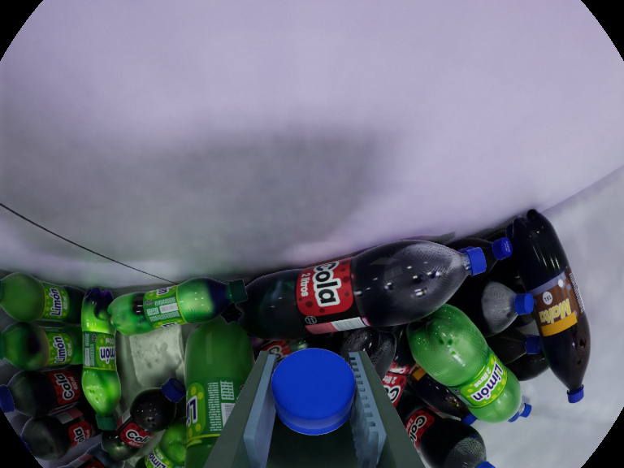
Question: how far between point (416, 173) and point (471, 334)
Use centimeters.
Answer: 26.5 centimeters

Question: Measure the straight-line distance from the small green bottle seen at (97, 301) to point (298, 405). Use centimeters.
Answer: 33.0 centimeters

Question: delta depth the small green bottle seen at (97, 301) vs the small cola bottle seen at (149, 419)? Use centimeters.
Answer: 4.0 centimeters

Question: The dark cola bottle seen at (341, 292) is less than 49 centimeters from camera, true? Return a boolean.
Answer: true

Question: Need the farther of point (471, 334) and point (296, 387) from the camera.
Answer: point (471, 334)

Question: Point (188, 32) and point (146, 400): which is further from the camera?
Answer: point (146, 400)

